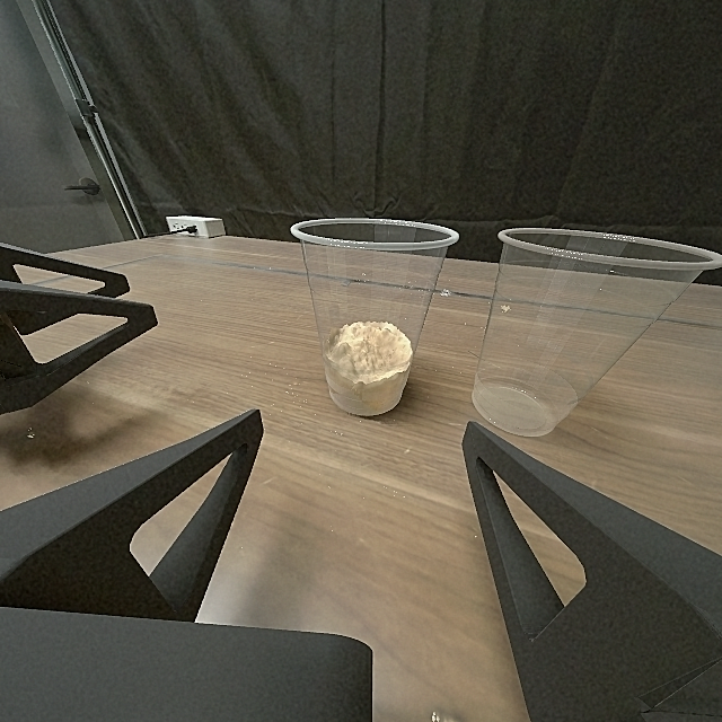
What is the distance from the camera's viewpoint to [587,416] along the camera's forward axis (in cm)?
20.3

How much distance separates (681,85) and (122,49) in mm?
1144

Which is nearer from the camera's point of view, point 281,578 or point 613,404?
point 281,578

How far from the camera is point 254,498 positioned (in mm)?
143

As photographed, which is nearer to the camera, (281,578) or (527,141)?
(281,578)

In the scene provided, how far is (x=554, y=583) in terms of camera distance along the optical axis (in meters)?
0.116

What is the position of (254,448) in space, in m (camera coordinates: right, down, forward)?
(-0.045, 0.037, 0.108)

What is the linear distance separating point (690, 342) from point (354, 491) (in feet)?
1.472

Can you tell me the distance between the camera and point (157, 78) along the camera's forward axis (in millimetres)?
614

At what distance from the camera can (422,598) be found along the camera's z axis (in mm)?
111

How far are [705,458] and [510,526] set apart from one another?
8.04 inches

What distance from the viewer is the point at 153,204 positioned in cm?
80.6

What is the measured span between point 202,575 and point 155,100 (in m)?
1.027

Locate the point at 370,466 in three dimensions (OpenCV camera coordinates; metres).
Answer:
(0.006, 0.066, 0.161)

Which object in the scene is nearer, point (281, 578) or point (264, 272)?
point (281, 578)

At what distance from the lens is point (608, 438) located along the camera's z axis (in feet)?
0.611

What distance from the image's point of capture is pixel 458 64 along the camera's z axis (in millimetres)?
479

